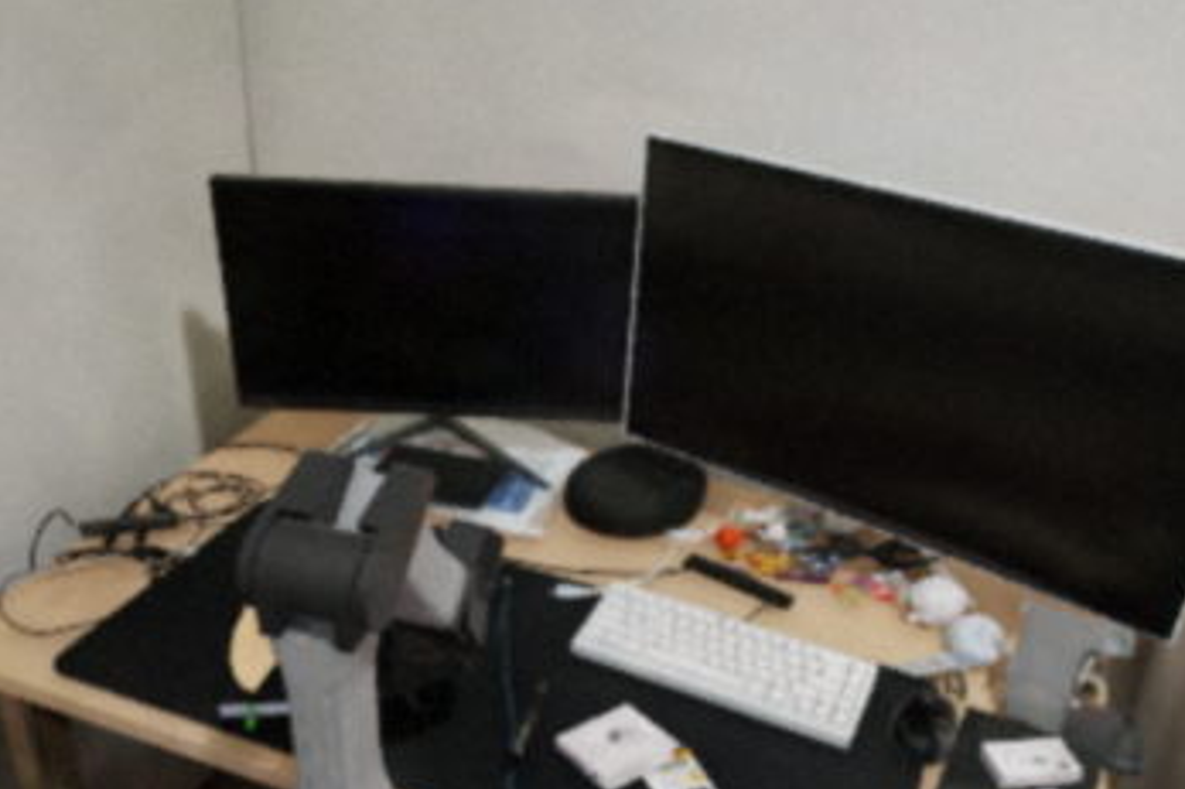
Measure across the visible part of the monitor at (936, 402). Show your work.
Actual span ≈ 40.0 cm
Endpoints: (905, 542), (982, 205)
Apparent span = √((982 - 905)² + (542 - 205)²) = 346 px
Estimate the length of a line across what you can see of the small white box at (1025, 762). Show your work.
Actual span ≈ 9.4 cm
Endpoints: (987, 766), (1075, 759)
Apparent span = √((1075 - 987)² + (766 - 759)²) = 88 px
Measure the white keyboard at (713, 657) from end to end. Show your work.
Actual span ≈ 31.6 cm
Endpoints: (591, 617), (863, 708)
Apparent span = √((863 - 591)² + (708 - 617)²) = 287 px
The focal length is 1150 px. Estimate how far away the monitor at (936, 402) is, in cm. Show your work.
Depth = focal length · actual span / apparent span = 1150 · 40.0 / 346 = 132.9 cm
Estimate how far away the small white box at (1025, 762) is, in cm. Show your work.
Depth = focal length · actual span / apparent span = 1150 · 9.4 / 88 = 122.8 cm
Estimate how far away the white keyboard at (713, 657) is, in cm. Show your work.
Depth = focal length · actual span / apparent span = 1150 · 31.6 / 287 = 126.6 cm
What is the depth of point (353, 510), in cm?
80.2
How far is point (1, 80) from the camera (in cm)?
134.3
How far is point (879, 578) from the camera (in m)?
1.474
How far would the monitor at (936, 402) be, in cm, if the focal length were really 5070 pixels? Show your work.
Depth = focal length · actual span / apparent span = 5070 · 40.0 / 346 = 586.1 cm
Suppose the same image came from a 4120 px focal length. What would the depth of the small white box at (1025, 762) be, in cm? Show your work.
Depth = focal length · actual span / apparent span = 4120 · 9.4 / 88 = 440.1 cm
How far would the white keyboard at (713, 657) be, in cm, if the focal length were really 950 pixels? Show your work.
Depth = focal length · actual span / apparent span = 950 · 31.6 / 287 = 104.6 cm
